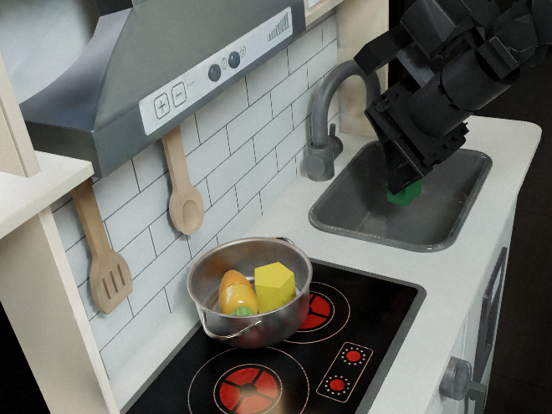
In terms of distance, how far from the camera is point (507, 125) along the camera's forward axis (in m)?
0.913

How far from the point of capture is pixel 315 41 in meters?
0.812

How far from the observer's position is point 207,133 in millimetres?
632

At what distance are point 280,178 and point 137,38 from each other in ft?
1.376

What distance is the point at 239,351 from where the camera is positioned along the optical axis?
1.880 feet

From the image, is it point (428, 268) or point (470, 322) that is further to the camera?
point (470, 322)

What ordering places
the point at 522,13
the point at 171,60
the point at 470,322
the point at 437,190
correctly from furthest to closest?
the point at 437,190
the point at 470,322
the point at 522,13
the point at 171,60

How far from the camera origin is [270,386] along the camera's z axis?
0.534m

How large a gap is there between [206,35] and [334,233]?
346 mm

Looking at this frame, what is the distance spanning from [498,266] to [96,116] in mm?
607

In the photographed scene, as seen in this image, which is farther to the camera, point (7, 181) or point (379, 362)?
point (379, 362)

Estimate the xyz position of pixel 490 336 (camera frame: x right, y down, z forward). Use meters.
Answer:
(0.310, 0.188, 0.893)

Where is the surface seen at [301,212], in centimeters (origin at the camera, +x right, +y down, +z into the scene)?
(3.2, 0.8, 77.0)

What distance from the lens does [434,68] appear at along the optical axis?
259.8 centimetres

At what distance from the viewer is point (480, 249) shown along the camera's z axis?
675 mm

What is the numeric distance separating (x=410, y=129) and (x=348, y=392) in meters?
0.297

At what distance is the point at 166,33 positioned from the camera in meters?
0.415
